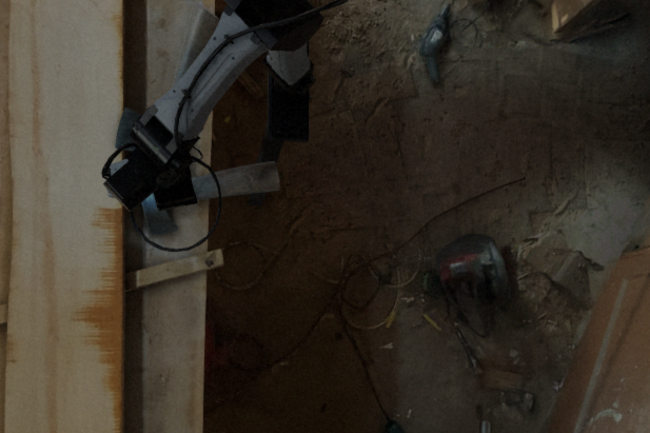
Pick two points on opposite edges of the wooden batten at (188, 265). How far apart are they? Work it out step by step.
Physical size ≈ 18.7 cm
Edges: (125, 282), (223, 256)
Apparent size = √((223 - 125)² + (282 - 256)²) = 101 px
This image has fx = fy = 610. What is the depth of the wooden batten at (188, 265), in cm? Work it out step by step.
Distance = focal length × physical size / apparent size = 610 × 18.7 / 101 = 112.9 cm
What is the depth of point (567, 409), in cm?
203.9
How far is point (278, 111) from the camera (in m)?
1.198
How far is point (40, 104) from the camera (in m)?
1.100
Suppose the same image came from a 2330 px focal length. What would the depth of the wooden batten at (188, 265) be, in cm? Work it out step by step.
Distance = focal length × physical size / apparent size = 2330 × 18.7 / 101 = 431.4 cm
